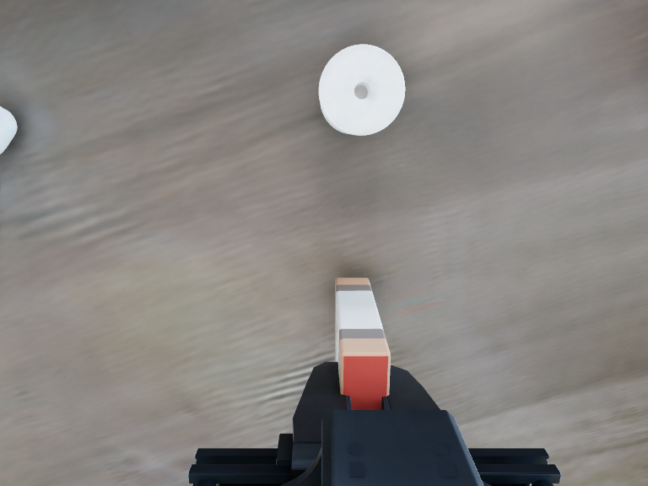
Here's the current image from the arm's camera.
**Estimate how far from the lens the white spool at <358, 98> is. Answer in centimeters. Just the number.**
15.0

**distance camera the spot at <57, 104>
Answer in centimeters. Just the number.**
19.6

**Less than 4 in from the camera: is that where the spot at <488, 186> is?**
Nope.

